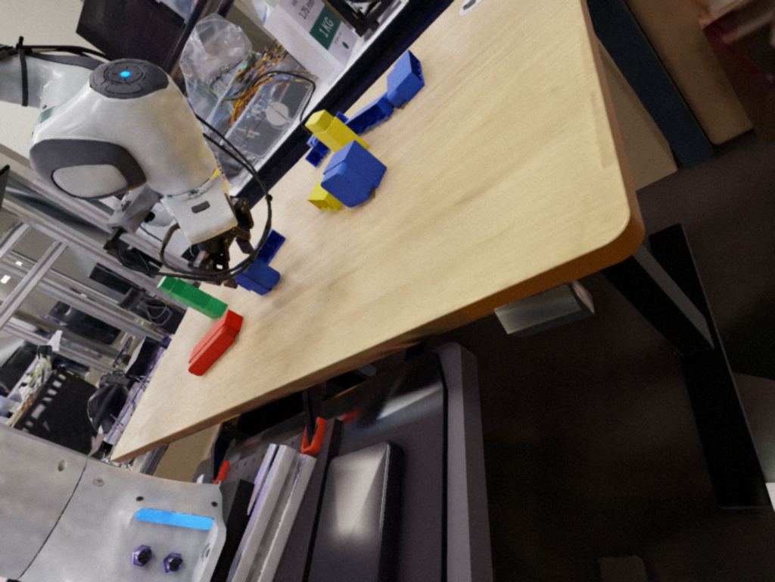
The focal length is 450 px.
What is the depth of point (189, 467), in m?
1.383
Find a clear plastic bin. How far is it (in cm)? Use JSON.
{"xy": [270, 91], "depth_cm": 134.1}
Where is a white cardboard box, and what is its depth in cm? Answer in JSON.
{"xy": [297, 30], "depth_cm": 111.6}
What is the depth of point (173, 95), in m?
0.475
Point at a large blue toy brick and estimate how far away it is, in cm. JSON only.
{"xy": [352, 174], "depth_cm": 62.4}
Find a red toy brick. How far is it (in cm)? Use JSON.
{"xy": [215, 337], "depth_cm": 78.4}
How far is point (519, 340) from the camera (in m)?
1.357
